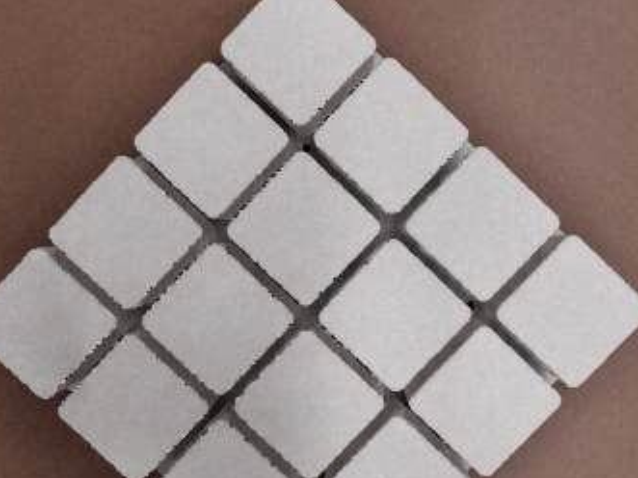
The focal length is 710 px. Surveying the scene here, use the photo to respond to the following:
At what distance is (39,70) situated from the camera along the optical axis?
207 millimetres

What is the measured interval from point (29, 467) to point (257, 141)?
0.388 feet

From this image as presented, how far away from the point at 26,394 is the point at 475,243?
0.445ft

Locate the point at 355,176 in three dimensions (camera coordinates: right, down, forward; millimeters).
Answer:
(9, -16, 178)

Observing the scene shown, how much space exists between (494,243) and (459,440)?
0.05 m

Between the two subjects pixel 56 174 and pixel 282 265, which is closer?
pixel 282 265

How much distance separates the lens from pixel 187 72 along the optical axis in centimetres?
20.5

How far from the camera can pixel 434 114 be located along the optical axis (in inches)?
6.97

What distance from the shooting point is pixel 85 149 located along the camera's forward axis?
207 mm

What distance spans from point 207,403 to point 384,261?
0.190 ft

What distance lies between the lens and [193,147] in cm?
18.0

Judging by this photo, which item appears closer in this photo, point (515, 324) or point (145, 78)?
point (515, 324)

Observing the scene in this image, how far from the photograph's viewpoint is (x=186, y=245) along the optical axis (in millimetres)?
180

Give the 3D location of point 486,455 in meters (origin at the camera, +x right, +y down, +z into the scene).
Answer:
(0.043, 0.055, 0.177)

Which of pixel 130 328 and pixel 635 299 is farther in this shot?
pixel 130 328

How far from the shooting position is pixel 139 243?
0.18 metres

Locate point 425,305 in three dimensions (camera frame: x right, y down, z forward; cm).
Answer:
(2.7, 1.7, 17.8)

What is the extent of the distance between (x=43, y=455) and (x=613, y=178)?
7.23 inches

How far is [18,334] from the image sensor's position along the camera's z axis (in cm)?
18.2

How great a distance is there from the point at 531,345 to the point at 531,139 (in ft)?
0.20

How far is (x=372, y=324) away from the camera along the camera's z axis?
178 millimetres
